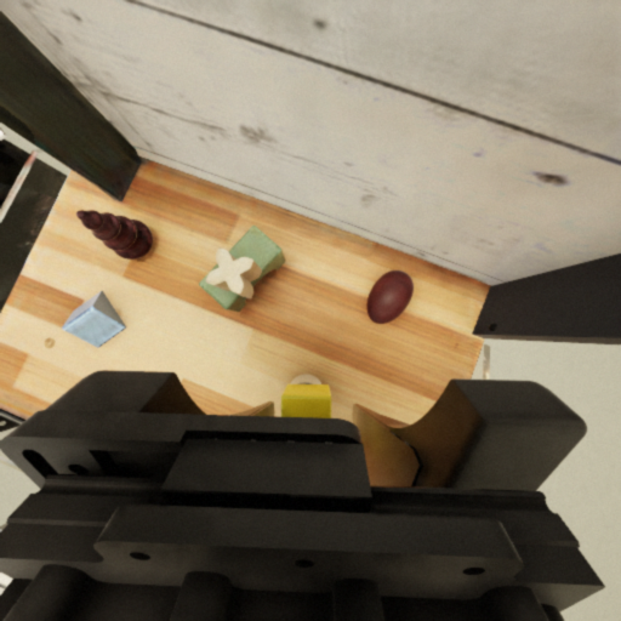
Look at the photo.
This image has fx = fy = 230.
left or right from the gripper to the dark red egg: right
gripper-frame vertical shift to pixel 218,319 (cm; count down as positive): -3
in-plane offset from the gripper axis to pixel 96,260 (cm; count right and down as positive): -19, -7
